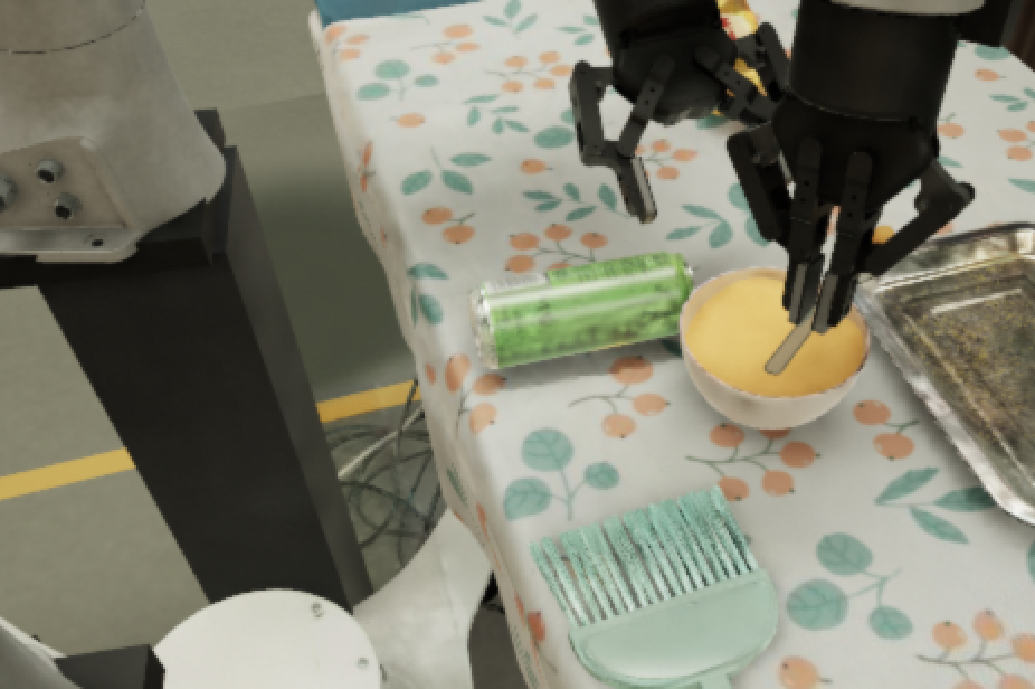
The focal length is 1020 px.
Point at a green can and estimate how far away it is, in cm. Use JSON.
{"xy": [555, 296], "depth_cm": 65.1}
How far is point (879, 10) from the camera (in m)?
0.434
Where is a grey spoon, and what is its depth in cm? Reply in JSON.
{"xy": [799, 334], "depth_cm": 55.5}
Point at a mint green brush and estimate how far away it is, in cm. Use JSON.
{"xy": [741, 627], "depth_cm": 54.4}
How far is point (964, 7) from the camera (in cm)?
43.9
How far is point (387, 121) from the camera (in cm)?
87.6
